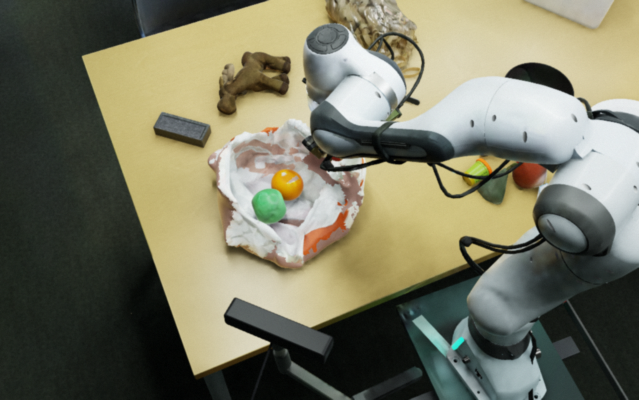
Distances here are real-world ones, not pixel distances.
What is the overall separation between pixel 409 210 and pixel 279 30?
0.633 m

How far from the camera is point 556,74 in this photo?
1742mm

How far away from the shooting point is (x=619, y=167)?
2.937ft

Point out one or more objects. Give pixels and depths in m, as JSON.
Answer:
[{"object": "green toy fruit", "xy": [267, 200], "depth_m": 1.516}, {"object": "dark grey block", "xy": [181, 125], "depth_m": 1.676}, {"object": "brown toy", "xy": [230, 88], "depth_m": 1.709}, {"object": "orange toy fruit", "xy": [291, 182], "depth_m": 1.560}]

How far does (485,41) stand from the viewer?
1.872m

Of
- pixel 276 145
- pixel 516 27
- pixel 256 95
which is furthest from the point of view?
pixel 516 27

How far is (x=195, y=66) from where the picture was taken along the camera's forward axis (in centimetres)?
181.3

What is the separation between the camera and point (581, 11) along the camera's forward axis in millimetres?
1869

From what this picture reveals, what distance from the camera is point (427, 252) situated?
5.082 ft

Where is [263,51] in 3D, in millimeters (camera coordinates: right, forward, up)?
(-146, 1843, 386)

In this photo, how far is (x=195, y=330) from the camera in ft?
4.753

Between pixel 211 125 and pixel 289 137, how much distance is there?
0.725 ft

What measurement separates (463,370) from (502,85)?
0.733m

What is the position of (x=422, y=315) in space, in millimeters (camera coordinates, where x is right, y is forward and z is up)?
(227, 1555, -253)

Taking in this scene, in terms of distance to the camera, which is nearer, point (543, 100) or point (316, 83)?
point (543, 100)

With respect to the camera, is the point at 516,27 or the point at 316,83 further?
the point at 516,27

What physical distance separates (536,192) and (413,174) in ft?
0.939

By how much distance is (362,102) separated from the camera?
110.2cm
